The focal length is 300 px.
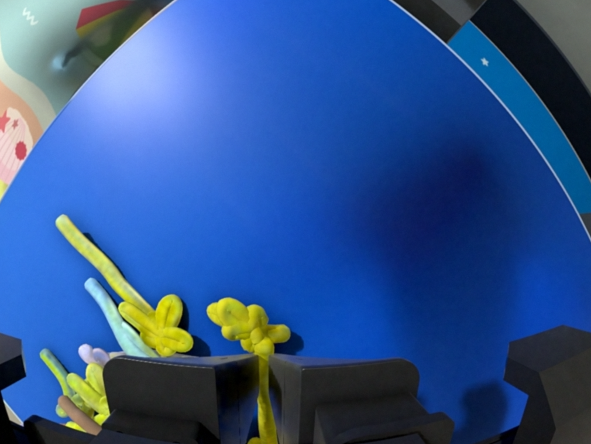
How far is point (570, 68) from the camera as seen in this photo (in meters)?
0.302

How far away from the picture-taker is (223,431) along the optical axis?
61mm

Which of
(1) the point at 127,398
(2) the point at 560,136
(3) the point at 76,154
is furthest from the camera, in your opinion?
(2) the point at 560,136

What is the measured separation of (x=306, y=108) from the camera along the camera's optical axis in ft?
0.488

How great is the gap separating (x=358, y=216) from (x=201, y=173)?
80 millimetres

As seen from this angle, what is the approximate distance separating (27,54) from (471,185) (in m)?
0.714

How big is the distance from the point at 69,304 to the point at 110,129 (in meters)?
0.101

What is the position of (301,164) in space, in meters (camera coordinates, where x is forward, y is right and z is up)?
(0.147, 0.003, 0.028)

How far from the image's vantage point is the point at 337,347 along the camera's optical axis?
0.144 meters

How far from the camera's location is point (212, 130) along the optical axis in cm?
14.4

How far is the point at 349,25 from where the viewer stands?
15.4 cm

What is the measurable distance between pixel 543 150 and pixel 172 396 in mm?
597

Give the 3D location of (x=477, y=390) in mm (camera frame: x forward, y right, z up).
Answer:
(150, 119, -107)

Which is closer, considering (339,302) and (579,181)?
(339,302)

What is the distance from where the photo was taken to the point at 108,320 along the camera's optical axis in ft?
0.413

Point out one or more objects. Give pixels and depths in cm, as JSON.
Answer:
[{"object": "brown pipe cleaner flower", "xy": [65, 401], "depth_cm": 10.4}]

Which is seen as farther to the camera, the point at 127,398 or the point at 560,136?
the point at 560,136

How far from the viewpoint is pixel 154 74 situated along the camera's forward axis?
0.468 feet
